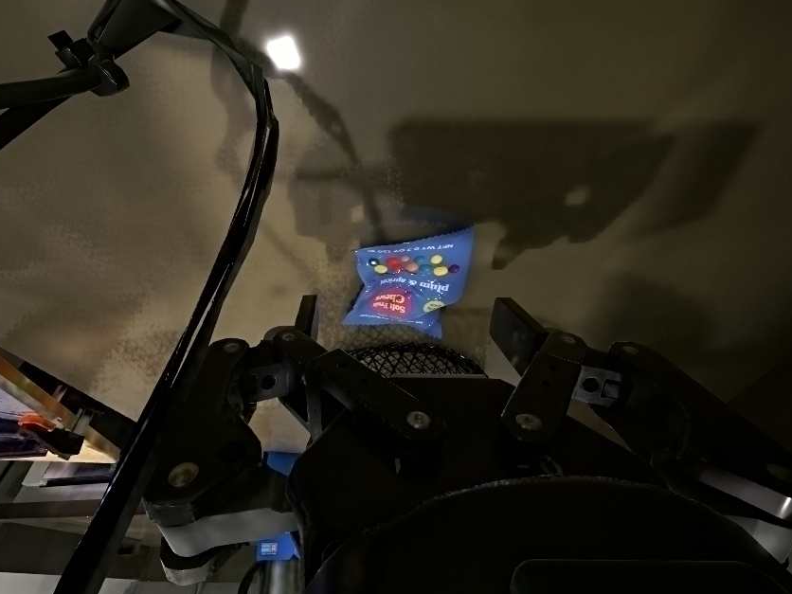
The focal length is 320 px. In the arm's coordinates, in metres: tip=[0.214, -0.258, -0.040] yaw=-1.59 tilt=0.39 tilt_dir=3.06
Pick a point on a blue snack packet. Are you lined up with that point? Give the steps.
Blue snack packet: pixel (409, 277)
Spot straight below the gripper: (397, 278)
Error right in the image ≈ 0.006 m
Error up in the image ≈ 0.002 m
Image right, in the arm's axes = (cos(yaw), sin(yaw)) = (cos(-1.59), sin(-1.59)) = (-0.019, -1.000)
Image up, in the arm's axes = (-sin(yaw), cos(yaw)) = (1.000, -0.019)
Move = error right × image right + error up × image up = 0.006 × (-0.019, -1.000) + 0.002 × (1.000, -0.019) = (0.002, -0.006) m
Target = tip + move = (0.214, -0.258) + (0.002, -0.006) = (0.216, -0.264) m
Length of the move = √(0.002² + (-0.006)²) = 0.006 m
Lined up (within 0.02 m)? 0.006 < 0.02, so yes
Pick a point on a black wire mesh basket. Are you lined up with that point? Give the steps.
Black wire mesh basket: pixel (373, 351)
Spot straight below the gripper: (397, 278)
Error right in the image ≈ -0.008 m
Error up in the image ≈ -0.085 m
Image right, in the arm's axes = (cos(yaw), sin(yaw)) = (cos(-1.59), sin(-1.59)) = (-0.019, -1.000)
Image up, in the arm's axes = (-sin(yaw), cos(yaw)) = (1.000, -0.019)
Move = error right × image right + error up × image up = -0.008 × (-0.019, -1.000) + (-0.085) × (1.000, -0.019) = (-0.085, 0.010) m
Target = tip + move = (0.214, -0.258) + (-0.085, 0.010) = (0.129, -0.248) m
Length of the move = √((-0.085)² + 0.010²) = 0.086 m
Lined up (within 0.02 m)? 0.086 ≥ 0.02, so no
